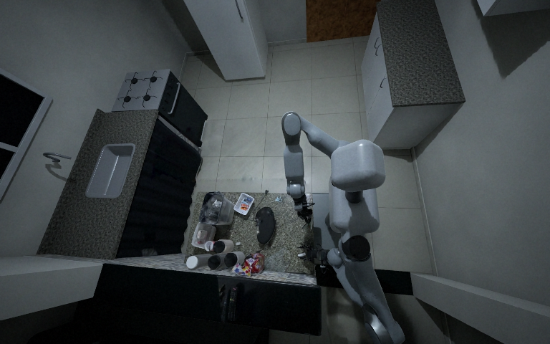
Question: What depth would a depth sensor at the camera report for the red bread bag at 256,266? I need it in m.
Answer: 1.28

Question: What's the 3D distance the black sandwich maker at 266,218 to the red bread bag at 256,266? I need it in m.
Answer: 0.33

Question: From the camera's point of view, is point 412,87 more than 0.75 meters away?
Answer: yes

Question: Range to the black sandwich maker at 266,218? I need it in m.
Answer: 1.48

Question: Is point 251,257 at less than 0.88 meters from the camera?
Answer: no

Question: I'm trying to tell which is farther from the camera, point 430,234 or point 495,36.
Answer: point 430,234

